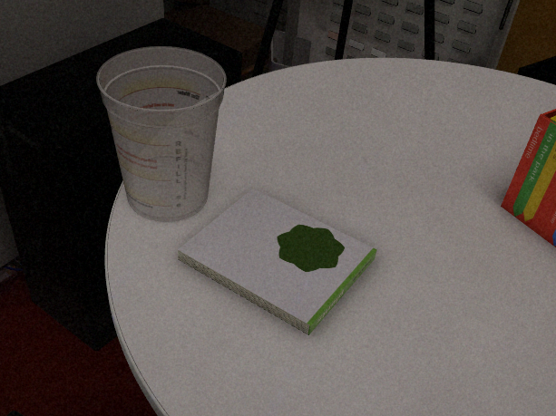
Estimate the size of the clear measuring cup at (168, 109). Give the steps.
Real size ≈ 13.4 cm
Endpoints: (152, 46), (196, 213)
Size in the image = √((196 - 152)² + (213 - 46)²) = 173 px
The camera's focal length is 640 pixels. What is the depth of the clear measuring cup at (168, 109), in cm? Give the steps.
Depth = focal length · real size / size in the image = 640 · 13.4 / 173 = 49.6 cm
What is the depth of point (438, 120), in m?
0.655
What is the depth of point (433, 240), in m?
0.523
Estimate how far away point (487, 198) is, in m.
0.568
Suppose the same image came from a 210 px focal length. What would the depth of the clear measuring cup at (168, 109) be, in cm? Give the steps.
Depth = focal length · real size / size in the image = 210 · 13.4 / 173 = 16.3 cm
